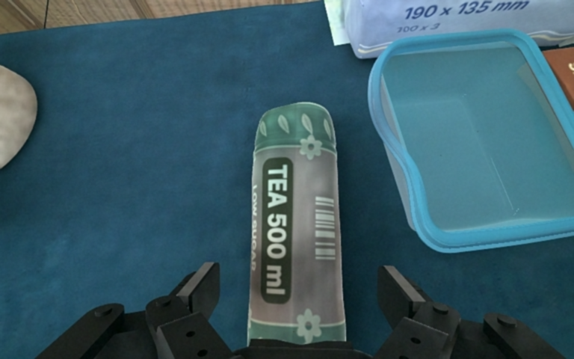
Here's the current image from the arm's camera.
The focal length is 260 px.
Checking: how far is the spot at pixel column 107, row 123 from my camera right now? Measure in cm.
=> Approx. 23.6 centimeters
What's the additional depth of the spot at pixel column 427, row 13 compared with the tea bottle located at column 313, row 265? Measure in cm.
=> Approx. 4.5 centimeters
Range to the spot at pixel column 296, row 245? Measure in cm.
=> Approx. 14.8 centimeters
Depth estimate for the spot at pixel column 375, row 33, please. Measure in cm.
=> Approx. 21.1 centimeters
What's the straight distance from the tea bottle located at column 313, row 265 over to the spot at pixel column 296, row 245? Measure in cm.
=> Approx. 1.5 centimeters
